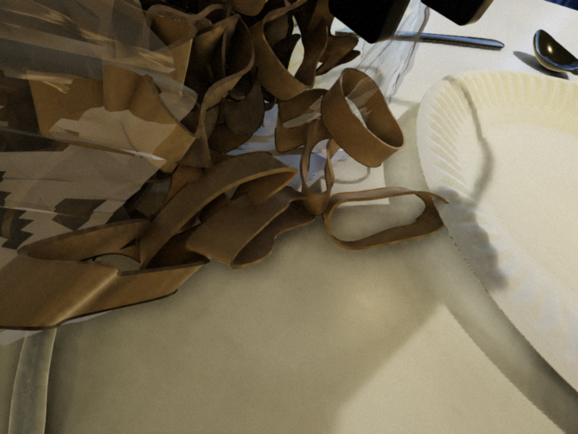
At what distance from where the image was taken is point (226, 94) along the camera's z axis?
6.5 cm

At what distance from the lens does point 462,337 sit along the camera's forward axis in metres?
0.07

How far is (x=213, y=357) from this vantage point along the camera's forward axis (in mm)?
62

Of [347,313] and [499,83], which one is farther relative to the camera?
[499,83]

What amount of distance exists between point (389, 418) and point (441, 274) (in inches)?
2.11

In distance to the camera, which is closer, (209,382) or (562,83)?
(209,382)

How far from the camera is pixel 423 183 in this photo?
0.11 metres

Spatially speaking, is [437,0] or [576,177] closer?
[437,0]

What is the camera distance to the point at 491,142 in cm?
12.7

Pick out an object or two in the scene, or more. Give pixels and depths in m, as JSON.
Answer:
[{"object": "black spoon", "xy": [541, 42], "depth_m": 0.206}]

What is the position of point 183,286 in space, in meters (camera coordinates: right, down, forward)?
(-0.037, 0.025, 0.071)

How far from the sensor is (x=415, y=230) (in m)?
0.09

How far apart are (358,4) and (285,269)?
0.268ft

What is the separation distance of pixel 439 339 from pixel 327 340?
0.130 ft

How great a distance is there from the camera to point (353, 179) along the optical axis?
10.4 centimetres

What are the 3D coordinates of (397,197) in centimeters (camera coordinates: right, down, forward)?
(5.4, -1.0, 10.0)

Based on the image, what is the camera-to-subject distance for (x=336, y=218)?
9.1cm

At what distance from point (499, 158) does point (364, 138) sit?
0.333ft
